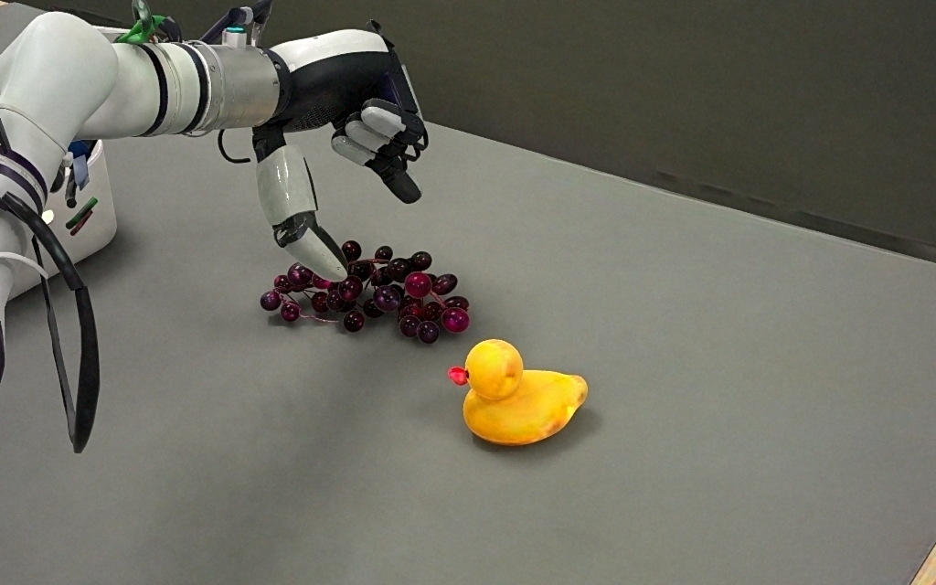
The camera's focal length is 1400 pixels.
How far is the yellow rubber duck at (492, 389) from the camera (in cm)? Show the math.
Real size ≈ 8.7 cm
Endpoints: (449, 369), (566, 424)
Apparent size = √((566 − 449)² + (424 − 369)²) = 129 px
Depth = focal length × real size ÷ apparent size = 1400 × 8.7 ÷ 129 = 94.4 cm
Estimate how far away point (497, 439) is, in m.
0.939
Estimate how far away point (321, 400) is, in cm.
101.3
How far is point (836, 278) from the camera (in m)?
1.054
